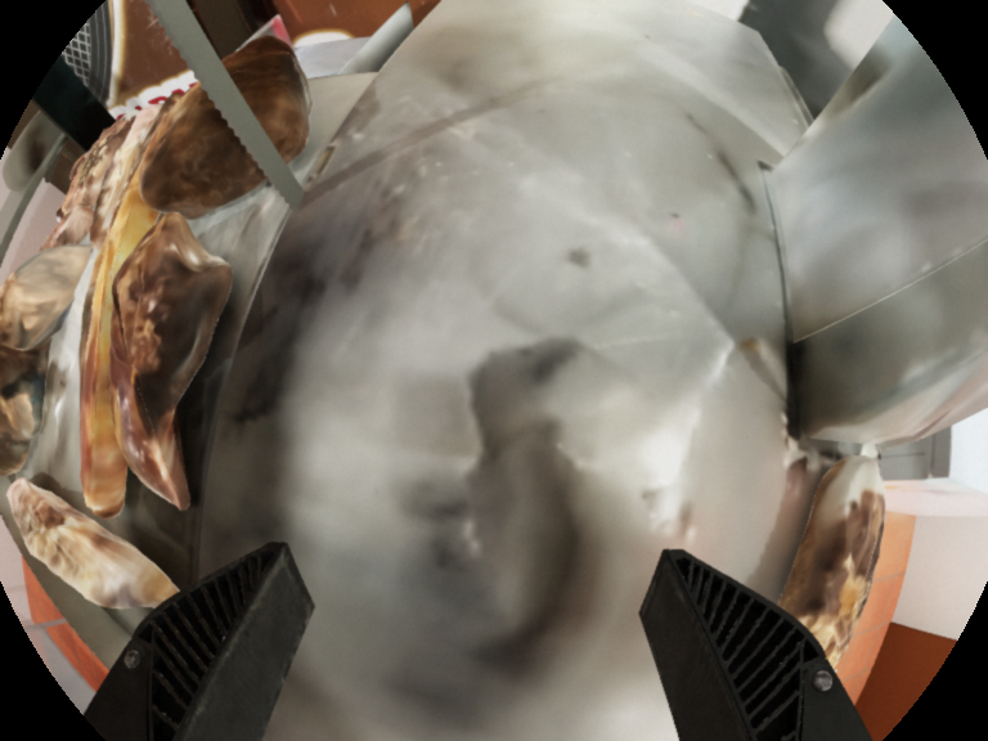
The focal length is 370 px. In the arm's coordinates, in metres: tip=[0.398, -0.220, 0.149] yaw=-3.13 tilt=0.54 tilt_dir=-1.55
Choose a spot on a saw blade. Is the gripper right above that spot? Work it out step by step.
Saw blade: pixel (211, 81)
Spot straight below the gripper: (495, 512)
Offset right in the image: about -0.117 m
Offset up in the image: about 0.162 m
Image right, in the arm's axes = (cos(yaw), sin(yaw)) = (cos(-3.13), sin(-3.13)) = (-1.000, -0.012)
Image up, in the arm's axes = (-sin(yaw), cos(yaw)) = (0.012, -1.000)
Move = offset right * image right + offset up * image up = -0.117 * (-1.000, -0.012) + 0.162 * (0.012, -1.000) = (0.119, -0.161) m
New position = tip + move = (0.398, -0.220) + (0.119, -0.161) = (0.517, -0.381) m
Distance to move = sqrt(0.119^2 + (-0.161)^2) = 0.200 m
Lined up (within 0.02 m)? 0.200 >= 0.02, so no
